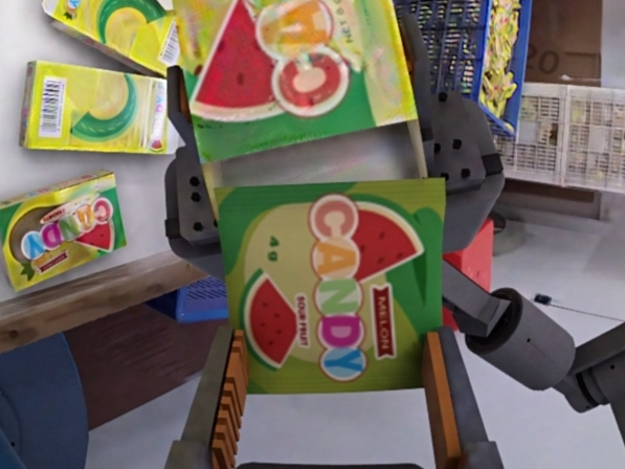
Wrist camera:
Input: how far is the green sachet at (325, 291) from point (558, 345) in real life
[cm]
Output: 40.5 cm
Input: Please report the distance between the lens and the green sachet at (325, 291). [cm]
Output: 13.1 cm
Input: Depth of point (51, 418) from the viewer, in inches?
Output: 29.9 in
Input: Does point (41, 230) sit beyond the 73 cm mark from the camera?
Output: no
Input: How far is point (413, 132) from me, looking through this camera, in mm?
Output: 134 mm
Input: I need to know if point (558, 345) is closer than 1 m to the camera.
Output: yes
